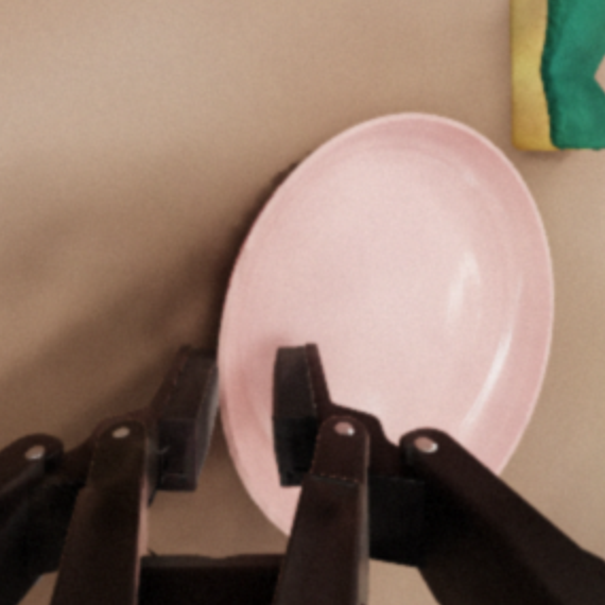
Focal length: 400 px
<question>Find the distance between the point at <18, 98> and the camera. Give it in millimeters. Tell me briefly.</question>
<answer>It's roughly 119 millimeters from the lens.</answer>
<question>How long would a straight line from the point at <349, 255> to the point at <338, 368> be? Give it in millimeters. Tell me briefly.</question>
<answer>Roughly 54 millimeters in a straight line.</answer>
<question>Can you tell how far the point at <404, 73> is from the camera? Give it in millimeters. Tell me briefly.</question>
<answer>It's roughly 192 millimeters from the lens.</answer>
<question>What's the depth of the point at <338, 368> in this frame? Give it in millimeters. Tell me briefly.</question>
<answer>The depth is 220 millimeters.</answer>
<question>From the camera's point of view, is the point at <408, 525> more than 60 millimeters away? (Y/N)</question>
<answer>Y</answer>
